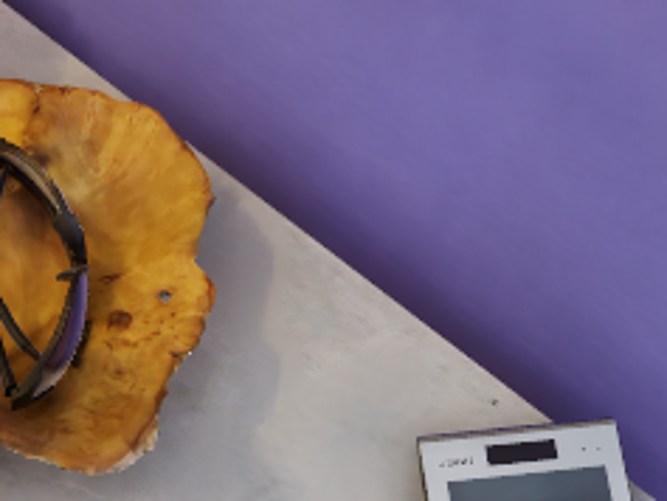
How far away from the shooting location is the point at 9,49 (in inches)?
41.08

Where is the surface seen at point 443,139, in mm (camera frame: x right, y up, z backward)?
(53, 54, -933)

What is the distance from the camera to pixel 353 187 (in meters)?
1.01

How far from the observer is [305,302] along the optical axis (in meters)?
0.98

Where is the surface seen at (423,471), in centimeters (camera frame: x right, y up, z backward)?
(4.2, -10.4, -91.3)

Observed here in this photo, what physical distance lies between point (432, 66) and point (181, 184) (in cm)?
14.4

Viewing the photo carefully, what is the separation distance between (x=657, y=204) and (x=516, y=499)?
0.16m

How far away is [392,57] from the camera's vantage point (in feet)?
3.01

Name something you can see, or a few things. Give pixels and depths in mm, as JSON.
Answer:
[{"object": "dark sunglasses", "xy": [43, 381], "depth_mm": 883}]

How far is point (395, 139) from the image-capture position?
3.141 ft

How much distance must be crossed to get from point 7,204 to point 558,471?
0.975 feet

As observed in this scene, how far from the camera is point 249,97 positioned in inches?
39.90

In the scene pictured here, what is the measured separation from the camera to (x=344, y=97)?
961 mm

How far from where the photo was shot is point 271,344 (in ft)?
3.17
